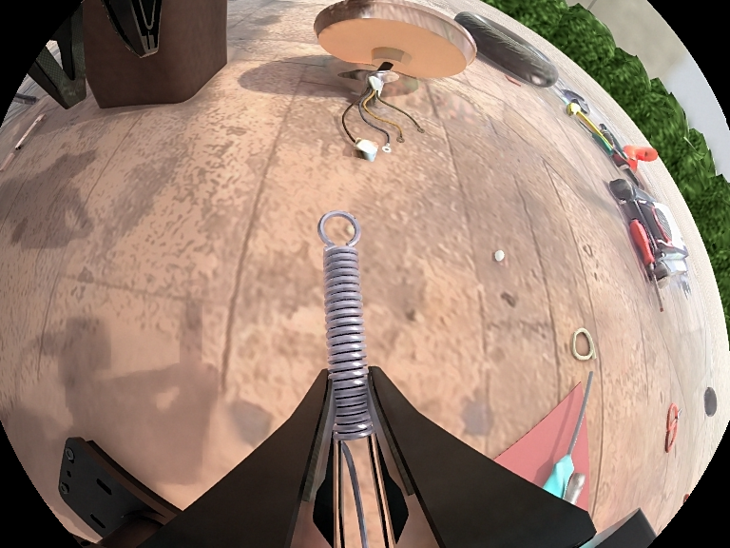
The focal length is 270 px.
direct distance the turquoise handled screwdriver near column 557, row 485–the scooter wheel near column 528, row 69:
905 mm
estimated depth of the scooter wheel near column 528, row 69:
516 mm
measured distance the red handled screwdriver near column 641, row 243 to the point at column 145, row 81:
891 mm
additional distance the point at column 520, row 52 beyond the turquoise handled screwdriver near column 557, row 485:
337 mm
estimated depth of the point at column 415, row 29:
196 mm
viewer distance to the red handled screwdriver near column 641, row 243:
361 mm
